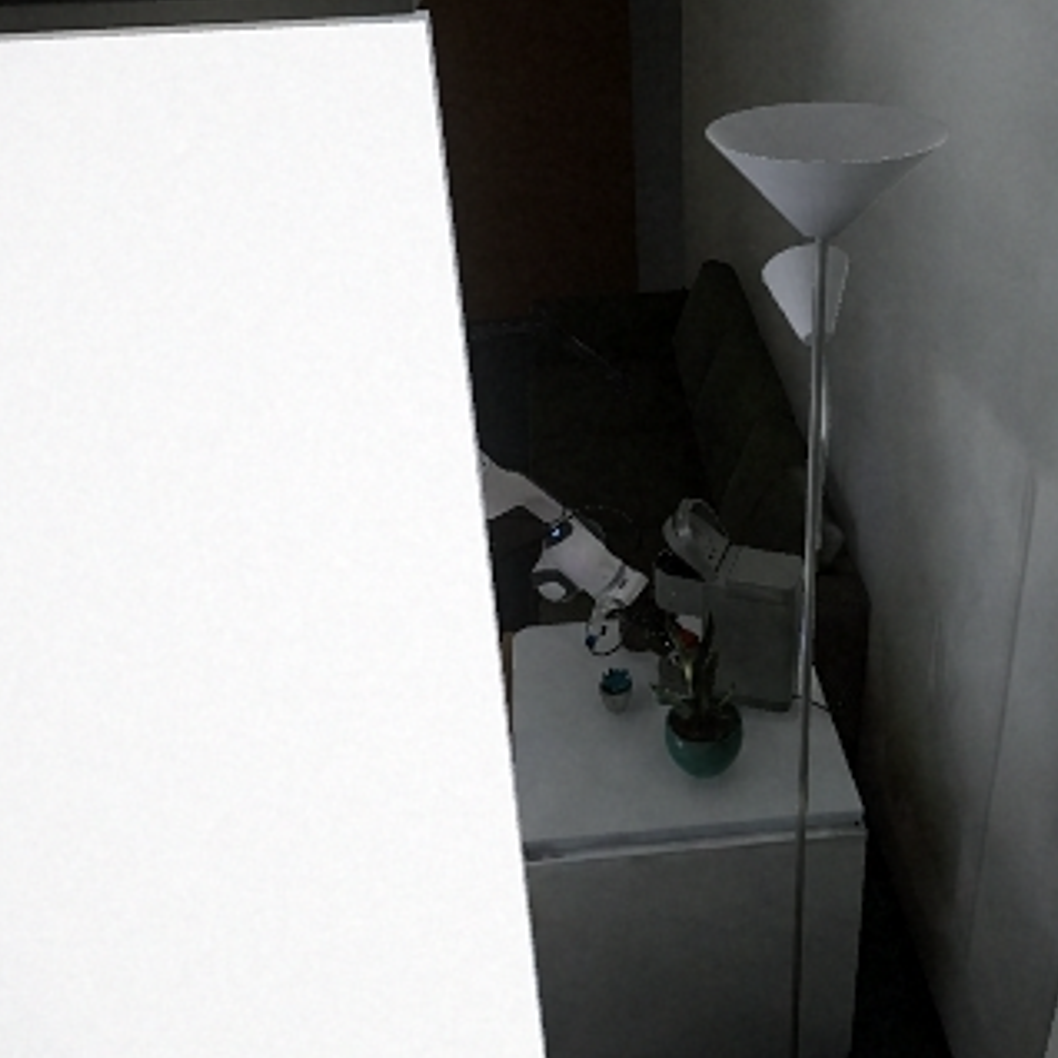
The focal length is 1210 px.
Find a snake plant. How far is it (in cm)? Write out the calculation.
Location: (713, 750)
Endpoints: (677, 632), (716, 777)
Apparent size = sqrt((716 - 677)**2 + (777 - 632)**2) = 150 px
Actual size ~ 27.1 cm
Distance = focal length * actual size / apparent size = 1210 * 27.1 / 150 = 218.6 cm
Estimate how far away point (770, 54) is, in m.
3.37
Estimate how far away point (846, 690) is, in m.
2.82
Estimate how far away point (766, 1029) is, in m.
2.28
